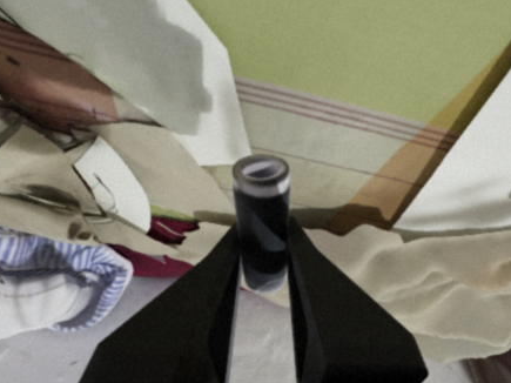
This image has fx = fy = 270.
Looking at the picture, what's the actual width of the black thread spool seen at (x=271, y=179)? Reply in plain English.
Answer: About 20mm, judging by the image.
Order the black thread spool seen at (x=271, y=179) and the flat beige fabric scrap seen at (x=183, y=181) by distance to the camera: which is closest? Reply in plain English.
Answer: Looks like the black thread spool.
